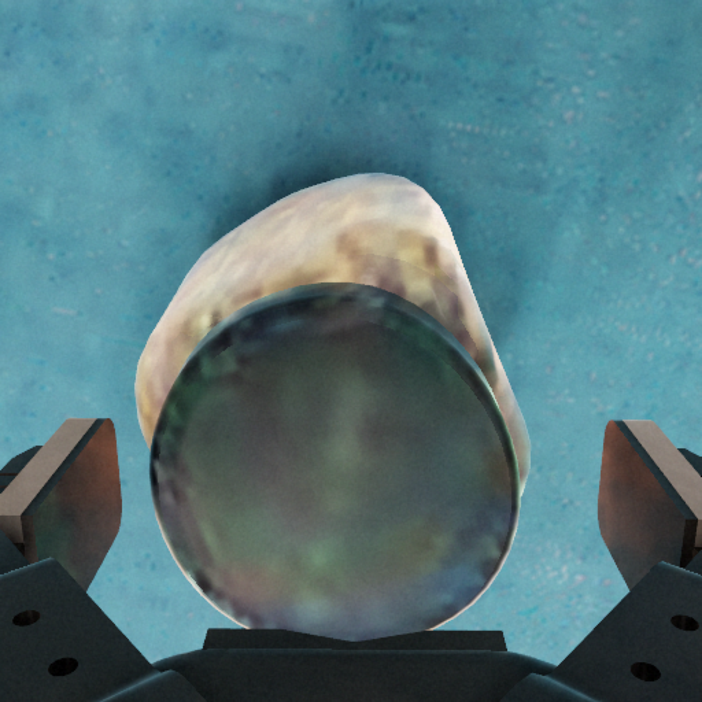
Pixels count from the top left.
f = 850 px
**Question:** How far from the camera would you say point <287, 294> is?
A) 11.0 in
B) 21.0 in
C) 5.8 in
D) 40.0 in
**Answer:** C

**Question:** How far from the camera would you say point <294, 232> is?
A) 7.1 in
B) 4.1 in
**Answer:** A

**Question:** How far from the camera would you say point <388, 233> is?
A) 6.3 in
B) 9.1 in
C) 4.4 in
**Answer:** A

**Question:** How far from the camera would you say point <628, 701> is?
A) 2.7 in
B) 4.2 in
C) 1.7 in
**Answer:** A

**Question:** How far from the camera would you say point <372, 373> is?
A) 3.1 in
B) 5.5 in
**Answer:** B

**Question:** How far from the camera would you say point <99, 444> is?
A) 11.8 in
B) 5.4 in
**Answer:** B

